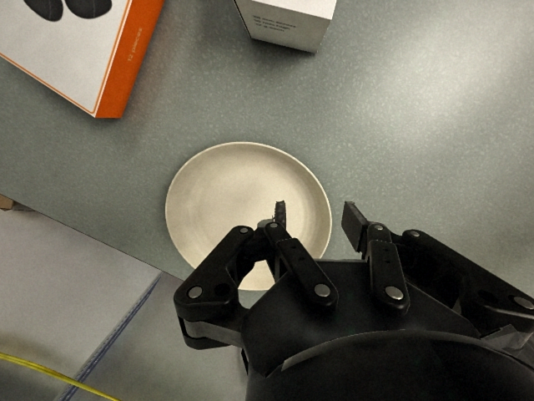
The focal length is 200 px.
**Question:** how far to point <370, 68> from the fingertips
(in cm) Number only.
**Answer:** 20.6

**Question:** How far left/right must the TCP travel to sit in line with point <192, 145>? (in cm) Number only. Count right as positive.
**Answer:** -16.0

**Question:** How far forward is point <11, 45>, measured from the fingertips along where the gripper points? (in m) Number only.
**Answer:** 0.105

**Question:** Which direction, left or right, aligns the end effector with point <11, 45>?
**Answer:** left

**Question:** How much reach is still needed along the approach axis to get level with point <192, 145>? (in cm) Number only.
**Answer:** 14.3

